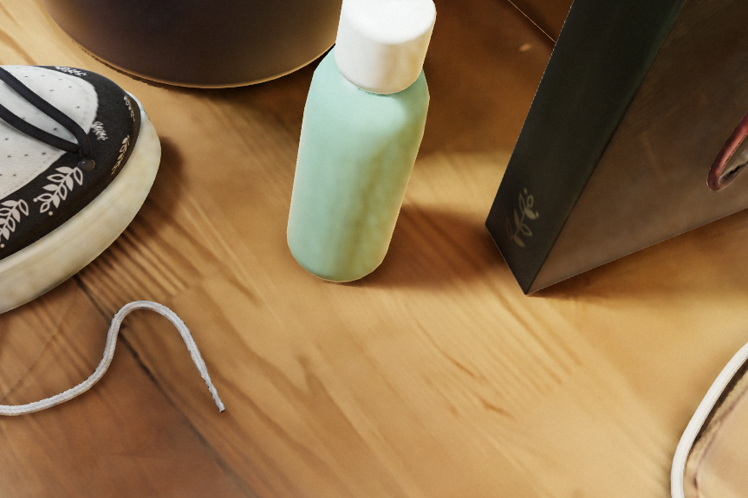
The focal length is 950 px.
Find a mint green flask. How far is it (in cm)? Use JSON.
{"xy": [387, 91], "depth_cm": 36.3}
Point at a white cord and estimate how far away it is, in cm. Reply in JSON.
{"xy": [113, 328], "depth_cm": 42.3}
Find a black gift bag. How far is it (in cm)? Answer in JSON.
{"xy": [663, 143], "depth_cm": 40.6}
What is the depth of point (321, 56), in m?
0.546
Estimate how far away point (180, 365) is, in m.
0.425
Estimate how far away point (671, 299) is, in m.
0.501
